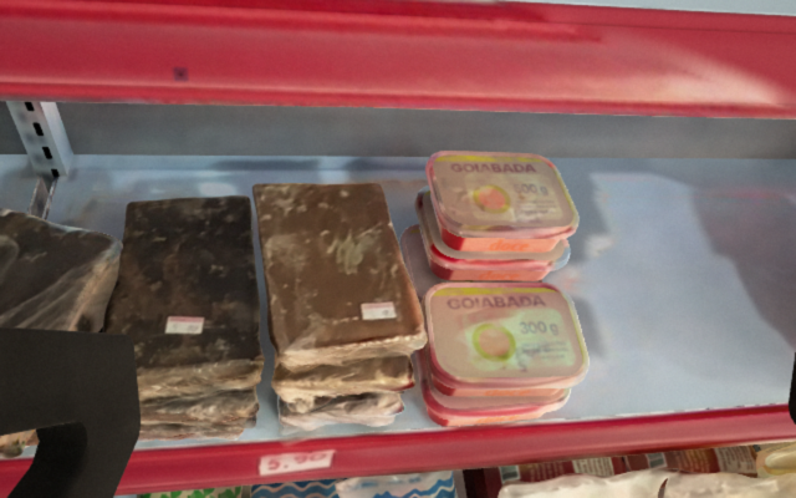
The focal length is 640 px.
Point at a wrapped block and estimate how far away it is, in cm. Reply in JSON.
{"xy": [214, 315], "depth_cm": 39.3}
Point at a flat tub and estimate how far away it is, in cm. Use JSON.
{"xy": [484, 320], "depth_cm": 46.1}
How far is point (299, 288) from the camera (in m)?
0.405
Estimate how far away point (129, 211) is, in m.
0.437
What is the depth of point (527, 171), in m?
0.510
